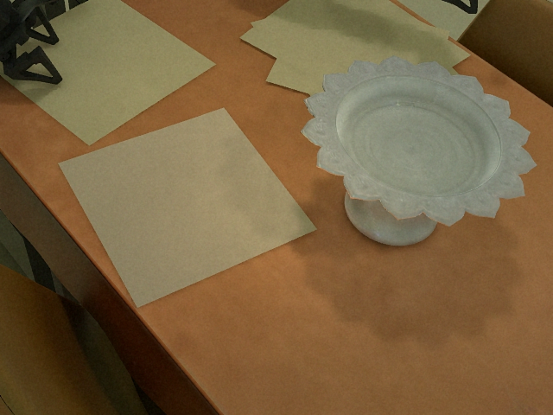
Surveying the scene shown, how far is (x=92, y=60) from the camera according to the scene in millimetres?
1218

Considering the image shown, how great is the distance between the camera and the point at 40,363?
87.7 centimetres

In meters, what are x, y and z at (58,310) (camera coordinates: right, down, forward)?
(-0.310, 0.147, 1.022)

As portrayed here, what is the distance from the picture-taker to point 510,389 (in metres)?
0.910

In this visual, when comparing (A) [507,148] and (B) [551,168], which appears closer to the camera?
(A) [507,148]

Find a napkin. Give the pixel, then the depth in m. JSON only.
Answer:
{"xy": [162, 189], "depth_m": 1.056}

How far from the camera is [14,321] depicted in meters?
0.879

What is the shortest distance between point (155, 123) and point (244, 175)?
0.577ft

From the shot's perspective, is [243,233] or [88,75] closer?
[243,233]

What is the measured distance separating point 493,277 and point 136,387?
585 millimetres

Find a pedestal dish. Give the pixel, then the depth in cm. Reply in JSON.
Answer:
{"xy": [456, 150], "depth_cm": 98.8}

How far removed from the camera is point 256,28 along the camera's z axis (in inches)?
51.70

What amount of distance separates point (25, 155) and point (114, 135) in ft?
0.442

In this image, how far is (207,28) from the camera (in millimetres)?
1306

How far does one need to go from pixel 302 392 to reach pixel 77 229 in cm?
38.4

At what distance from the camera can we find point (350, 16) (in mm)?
1365

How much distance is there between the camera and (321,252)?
1.016 m

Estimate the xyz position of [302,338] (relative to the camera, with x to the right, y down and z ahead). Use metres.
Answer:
(0.034, 0.168, 0.926)

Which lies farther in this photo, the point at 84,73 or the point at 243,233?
the point at 84,73
